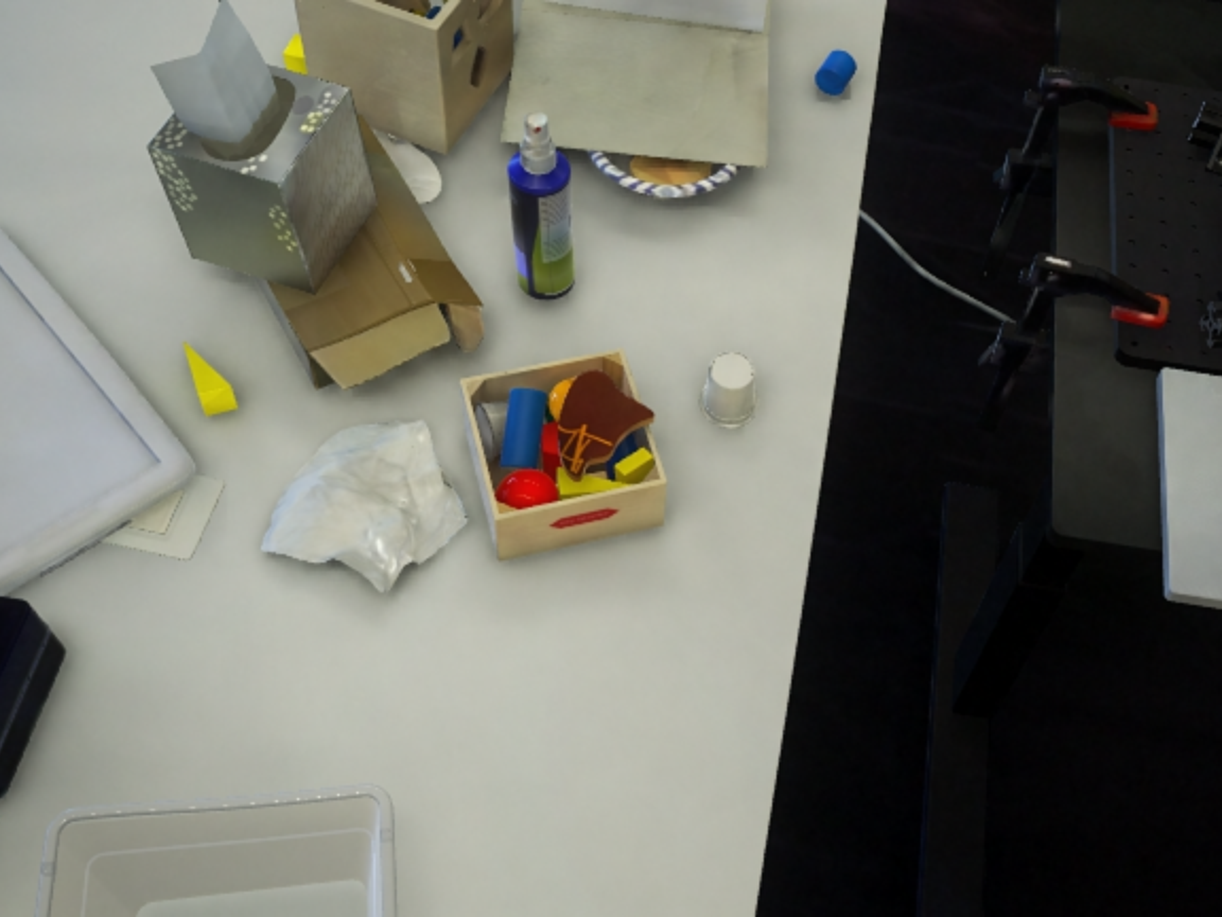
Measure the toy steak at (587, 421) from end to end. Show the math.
Real size: about 6.8 cm
Endpoints: (557, 448), (622, 392)
Apparent size = sqrt((622 - 557)^2 + (448 - 392)^2) = 86 px
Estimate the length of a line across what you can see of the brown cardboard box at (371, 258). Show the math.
Real size: about 15.8 cm
Endpoints: (278, 318), (430, 222)
Apparent size = sqrt((430 - 278)^2 + (318 - 222)^2) = 180 px
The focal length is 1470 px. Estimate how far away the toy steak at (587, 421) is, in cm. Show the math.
Distance from the camera = focal length * real size / apparent size = 1470 * 6.8 / 86 = 116.2 cm
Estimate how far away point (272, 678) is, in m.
1.053
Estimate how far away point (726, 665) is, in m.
1.090
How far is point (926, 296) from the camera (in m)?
2.304
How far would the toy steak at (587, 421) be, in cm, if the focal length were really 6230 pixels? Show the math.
Distance from the camera = focal length * real size / apparent size = 6230 * 6.8 / 86 = 492.6 cm
